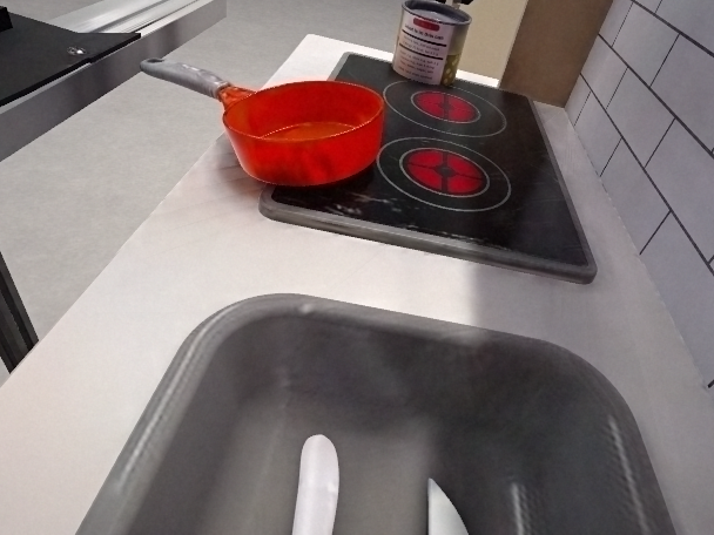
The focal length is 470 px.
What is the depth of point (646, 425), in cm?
19.3
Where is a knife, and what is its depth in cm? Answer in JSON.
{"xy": [440, 505], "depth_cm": 19.2}
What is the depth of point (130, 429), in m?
0.148
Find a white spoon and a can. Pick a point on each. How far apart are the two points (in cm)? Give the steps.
White spoon: at (324, 476), depth ≈ 19.1 cm
Can: at (421, 56), depth ≈ 41.4 cm
Offset across the image ≈ 26.8 cm
Depth offset = 41.4 − 19.1 = 22.3 cm
Total distance = √(offset across the image² + depth offset²) = √(26.8² + 22.3²) = 34.9 cm
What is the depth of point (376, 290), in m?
0.220
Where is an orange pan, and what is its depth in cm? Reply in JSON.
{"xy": [275, 128], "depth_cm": 30.0}
